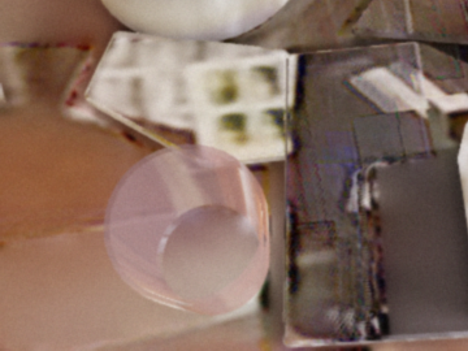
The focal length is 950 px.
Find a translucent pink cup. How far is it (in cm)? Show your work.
Position in the image: (167, 239)
Edge pixels: (186, 144), (186, 310)
Size in the image = 310 - 144 = 166 px
True size: about 7.4 cm
Depth = focal length * true size / size in the image = 950 * 7.4 / 166 = 42.3 cm
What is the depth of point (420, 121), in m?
0.484
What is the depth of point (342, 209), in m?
0.469
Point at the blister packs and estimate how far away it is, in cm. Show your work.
Position in the image: (238, 103)
Edge pixels: (88, 86), (285, 108)
Size in the image = sqrt((285 - 88)^2 + (108 - 86)^2) = 198 px
True size: about 10.6 cm
Depth = focal length * true size / size in the image = 950 * 10.6 / 198 = 50.9 cm
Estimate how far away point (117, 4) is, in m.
0.496
